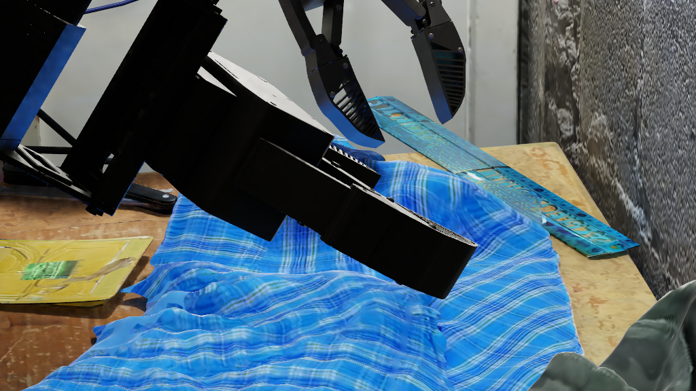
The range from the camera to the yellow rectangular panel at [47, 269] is one hundred seventy-six centimetres.
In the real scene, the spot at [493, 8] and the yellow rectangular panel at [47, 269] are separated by fifty centimetres, point to point.
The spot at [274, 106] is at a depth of one hundred fourteen centimetres.
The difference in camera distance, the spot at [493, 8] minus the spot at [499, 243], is thirty-two centimetres.
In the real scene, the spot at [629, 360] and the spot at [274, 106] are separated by twenty-eight centimetres, point to point.
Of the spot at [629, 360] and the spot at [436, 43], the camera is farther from the spot at [436, 43].
